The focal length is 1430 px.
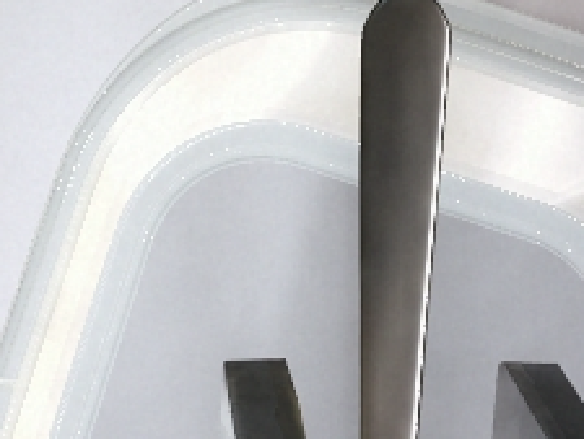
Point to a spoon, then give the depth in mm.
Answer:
[390, 424], 229 mm

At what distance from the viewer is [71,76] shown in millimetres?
271

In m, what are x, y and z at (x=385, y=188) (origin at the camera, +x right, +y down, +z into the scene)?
(0.014, -0.005, 0.222)

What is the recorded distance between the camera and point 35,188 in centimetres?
26.8

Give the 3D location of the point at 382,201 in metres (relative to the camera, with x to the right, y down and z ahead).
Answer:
(0.014, -0.003, 0.223)

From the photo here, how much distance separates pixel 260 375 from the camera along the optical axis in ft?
0.54

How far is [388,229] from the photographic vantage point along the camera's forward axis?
0.734 ft

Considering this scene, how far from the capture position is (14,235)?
26.7cm

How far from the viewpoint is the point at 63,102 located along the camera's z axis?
271 millimetres

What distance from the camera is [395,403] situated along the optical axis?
229 mm

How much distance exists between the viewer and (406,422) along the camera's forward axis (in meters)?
0.23
